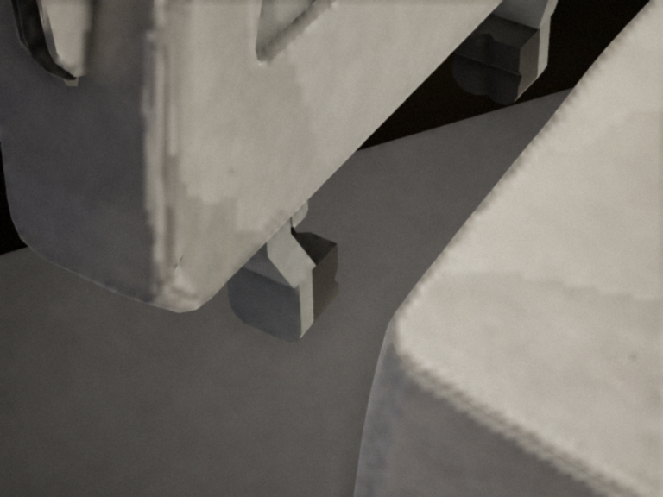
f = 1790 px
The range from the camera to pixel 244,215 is 301 mm.
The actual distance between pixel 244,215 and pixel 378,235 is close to 155 mm.
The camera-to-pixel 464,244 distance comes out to 343 mm.
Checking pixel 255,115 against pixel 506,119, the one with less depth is pixel 255,115.
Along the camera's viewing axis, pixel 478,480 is 335 mm out.
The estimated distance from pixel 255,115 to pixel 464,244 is 67 mm.
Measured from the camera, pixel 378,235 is 454 mm away.
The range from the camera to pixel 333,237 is 452 mm.
